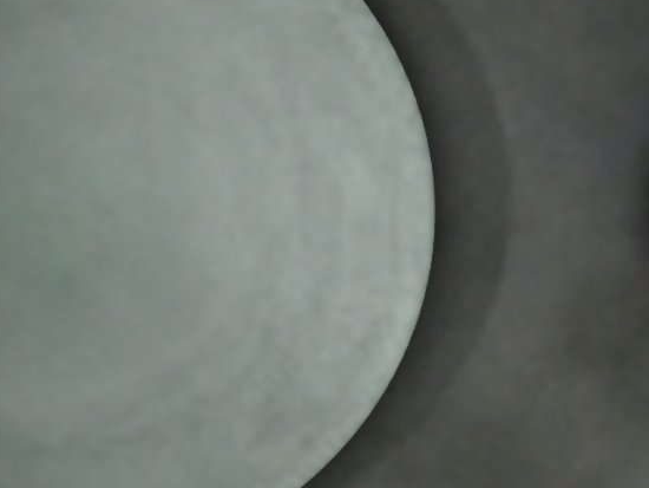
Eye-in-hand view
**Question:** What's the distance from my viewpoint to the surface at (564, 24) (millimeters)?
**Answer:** The depth is 205 millimeters.

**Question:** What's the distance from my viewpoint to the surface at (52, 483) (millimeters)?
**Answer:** The depth is 203 millimeters.

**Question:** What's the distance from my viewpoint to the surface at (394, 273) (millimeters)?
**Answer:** The depth is 199 millimeters.

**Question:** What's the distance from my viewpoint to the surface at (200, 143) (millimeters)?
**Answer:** The depth is 190 millimeters.

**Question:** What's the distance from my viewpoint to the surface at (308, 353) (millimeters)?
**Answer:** The depth is 205 millimeters.

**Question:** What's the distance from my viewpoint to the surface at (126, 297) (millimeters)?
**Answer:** The depth is 197 millimeters.

